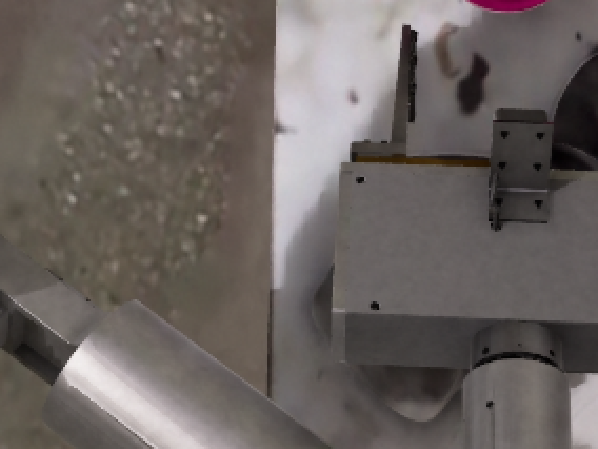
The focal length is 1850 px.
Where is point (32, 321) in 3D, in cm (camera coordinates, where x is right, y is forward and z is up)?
(-12.0, 83.5, -4.3)

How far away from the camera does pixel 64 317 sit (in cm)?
81.5

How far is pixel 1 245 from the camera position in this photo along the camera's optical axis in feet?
2.713

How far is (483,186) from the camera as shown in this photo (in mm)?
852

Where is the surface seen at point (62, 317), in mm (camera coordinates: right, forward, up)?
(-104, 815, -41)

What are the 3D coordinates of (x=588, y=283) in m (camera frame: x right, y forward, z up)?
(0.128, 0.821, -0.026)

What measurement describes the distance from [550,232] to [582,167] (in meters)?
0.187

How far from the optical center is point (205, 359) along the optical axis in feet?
2.669

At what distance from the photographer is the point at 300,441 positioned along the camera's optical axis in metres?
0.796

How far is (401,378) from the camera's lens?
1.039 m

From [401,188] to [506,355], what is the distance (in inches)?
3.79

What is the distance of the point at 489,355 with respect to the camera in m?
0.808

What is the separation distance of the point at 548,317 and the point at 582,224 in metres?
0.053

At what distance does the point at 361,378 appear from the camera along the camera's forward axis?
1.044m

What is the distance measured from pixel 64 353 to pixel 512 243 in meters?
0.208

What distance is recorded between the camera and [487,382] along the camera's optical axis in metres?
0.797
